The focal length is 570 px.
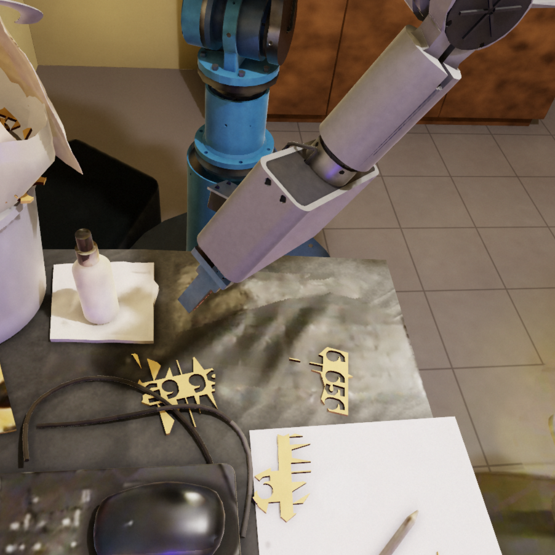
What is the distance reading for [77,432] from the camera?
51.4 cm

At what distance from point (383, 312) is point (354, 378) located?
0.097m

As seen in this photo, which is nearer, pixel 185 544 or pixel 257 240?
pixel 257 240

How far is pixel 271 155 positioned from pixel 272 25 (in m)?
0.468

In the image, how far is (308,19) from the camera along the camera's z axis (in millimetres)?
1894

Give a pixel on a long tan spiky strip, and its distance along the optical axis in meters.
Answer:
(277,483), 0.497 meters

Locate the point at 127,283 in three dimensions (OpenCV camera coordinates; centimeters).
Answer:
(-16.4, 0.7, 62.3)

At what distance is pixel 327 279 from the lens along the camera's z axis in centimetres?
66.6

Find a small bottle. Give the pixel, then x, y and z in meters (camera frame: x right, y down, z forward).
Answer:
(90, 293), at (-0.179, 0.016, 0.544)

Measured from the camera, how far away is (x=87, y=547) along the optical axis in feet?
1.419

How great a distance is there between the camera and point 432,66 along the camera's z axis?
0.334 meters

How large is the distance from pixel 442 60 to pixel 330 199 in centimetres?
10.9

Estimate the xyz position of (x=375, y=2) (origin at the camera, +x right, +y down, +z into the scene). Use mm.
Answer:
(322, -903, 1877)

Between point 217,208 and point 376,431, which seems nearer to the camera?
point 217,208

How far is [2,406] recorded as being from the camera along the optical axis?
1.701ft

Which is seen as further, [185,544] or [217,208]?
[217,208]

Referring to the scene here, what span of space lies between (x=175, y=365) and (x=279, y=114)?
1786 mm

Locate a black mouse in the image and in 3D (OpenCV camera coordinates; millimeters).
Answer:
(120, 520), at (-116, 179, 423)

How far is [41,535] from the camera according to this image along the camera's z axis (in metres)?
0.435

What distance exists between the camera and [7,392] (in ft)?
1.735
